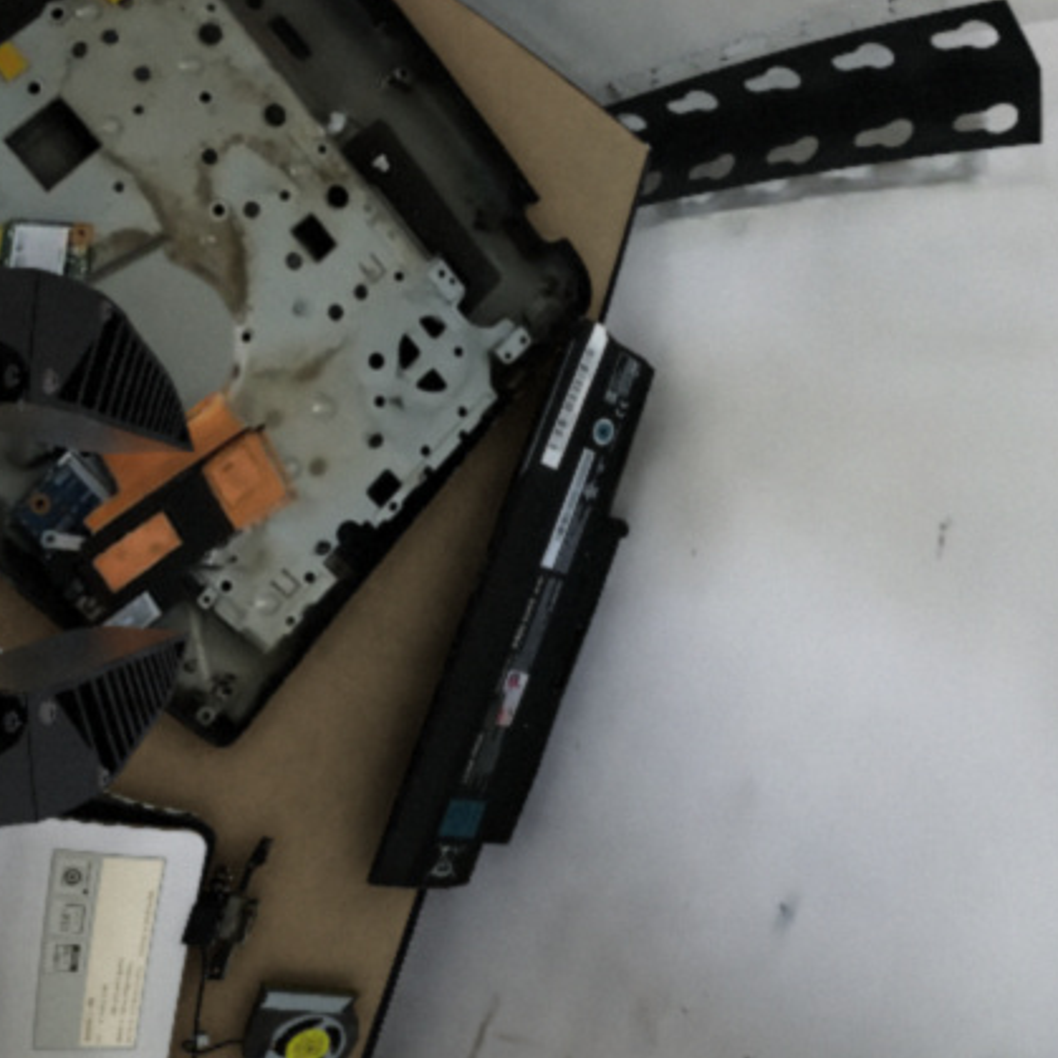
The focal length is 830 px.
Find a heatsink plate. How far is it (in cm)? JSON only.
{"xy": [165, 511], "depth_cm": 21.7}
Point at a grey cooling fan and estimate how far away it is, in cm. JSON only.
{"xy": [296, 1044], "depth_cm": 26.3}
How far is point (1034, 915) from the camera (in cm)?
16.5
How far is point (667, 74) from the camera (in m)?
0.356
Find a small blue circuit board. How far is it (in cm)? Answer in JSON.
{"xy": [77, 501], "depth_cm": 20.6}
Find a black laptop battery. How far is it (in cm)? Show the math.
Pixel: (526, 660)
Opposite edges: (430, 888), (627, 348)
Size in the image = sqrt((627 - 430)^2 + (888 - 348)^2) = 575 px
Actual size: about 20.7 cm
Depth = focal length * actual size / size in the image = 830 * 20.7 / 575 = 29.9 cm
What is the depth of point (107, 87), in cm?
18.9
